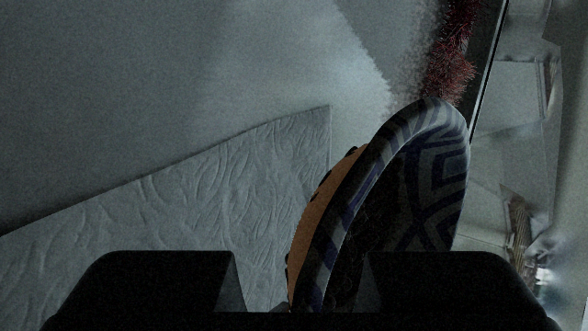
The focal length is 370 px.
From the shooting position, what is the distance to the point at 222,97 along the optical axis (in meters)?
0.207

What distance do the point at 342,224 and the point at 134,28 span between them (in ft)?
0.386

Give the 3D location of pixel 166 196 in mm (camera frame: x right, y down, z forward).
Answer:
(-64, 16, 186)

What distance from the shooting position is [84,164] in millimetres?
148

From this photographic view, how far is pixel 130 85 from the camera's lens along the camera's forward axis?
158 mm

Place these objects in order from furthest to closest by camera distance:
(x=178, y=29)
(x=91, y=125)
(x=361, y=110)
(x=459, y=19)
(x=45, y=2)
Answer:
(x=459, y=19), (x=361, y=110), (x=178, y=29), (x=91, y=125), (x=45, y=2)

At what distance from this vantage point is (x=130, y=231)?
0.173 meters

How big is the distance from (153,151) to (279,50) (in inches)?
4.40

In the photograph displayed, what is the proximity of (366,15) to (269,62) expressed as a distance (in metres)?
0.154

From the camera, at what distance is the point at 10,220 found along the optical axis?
13.0cm

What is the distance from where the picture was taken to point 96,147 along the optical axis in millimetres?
151

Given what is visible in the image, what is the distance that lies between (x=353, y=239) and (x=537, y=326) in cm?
15.5

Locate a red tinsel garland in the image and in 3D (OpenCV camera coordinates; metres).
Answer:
[443, 83], at (0.232, -0.128, 0.571)

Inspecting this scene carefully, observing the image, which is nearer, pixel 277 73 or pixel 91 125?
pixel 91 125

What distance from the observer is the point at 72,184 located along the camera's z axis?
0.146m

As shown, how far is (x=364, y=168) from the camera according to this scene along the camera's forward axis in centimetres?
11.9

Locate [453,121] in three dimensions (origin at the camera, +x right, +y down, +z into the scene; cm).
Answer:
(7.1, -1.9, 16.4)
